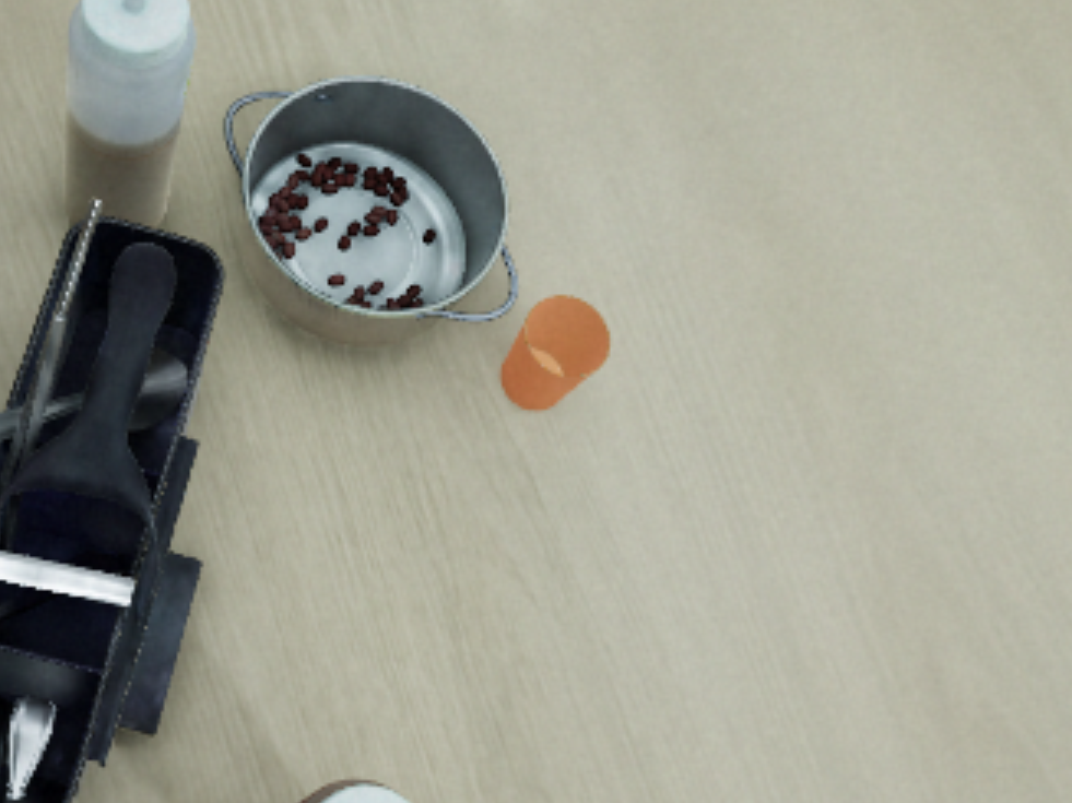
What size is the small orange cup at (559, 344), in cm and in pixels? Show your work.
Actual span ≈ 5.9 cm
Opposite edges: (508, 396), (596, 308)
Apparent span = √((596 − 508)² + (396 − 308)²) = 124 px
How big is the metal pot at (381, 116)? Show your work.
Actual span ≈ 12.2 cm
Opposite edges: (239, 229), (507, 189)
Apparent span = √((507 − 239)² + (229 − 189)²) = 271 px
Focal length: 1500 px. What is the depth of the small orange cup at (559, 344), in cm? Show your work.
Depth = focal length × actual span ÷ apparent span = 1500 × 5.9 ÷ 124 = 71.4 cm
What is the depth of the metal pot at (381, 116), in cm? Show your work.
Depth = focal length × actual span ÷ apparent span = 1500 × 12.2 ÷ 271 = 67.5 cm
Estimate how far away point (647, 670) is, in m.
0.662
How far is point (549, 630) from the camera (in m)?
0.658
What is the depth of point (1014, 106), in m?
0.852
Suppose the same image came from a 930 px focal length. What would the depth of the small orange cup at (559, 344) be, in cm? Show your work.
Depth = focal length × actual span ÷ apparent span = 930 × 5.9 ÷ 124 = 44.2 cm
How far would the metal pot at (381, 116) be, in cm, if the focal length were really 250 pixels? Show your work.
Depth = focal length × actual span ÷ apparent span = 250 × 12.2 ÷ 271 = 11.3 cm
